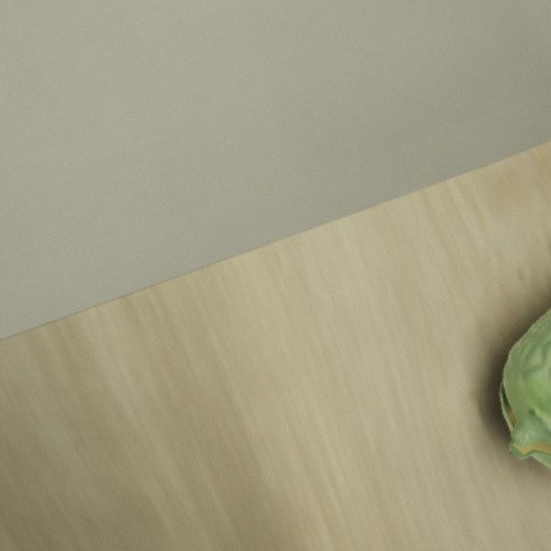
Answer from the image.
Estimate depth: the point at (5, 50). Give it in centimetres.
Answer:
95.5 centimetres
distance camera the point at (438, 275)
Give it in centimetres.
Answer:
23.8 centimetres
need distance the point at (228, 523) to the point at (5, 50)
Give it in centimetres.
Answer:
85.2 centimetres
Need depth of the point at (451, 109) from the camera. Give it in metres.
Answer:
1.128 metres
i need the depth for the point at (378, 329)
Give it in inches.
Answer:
9.0 inches
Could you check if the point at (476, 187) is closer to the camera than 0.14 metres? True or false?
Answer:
false
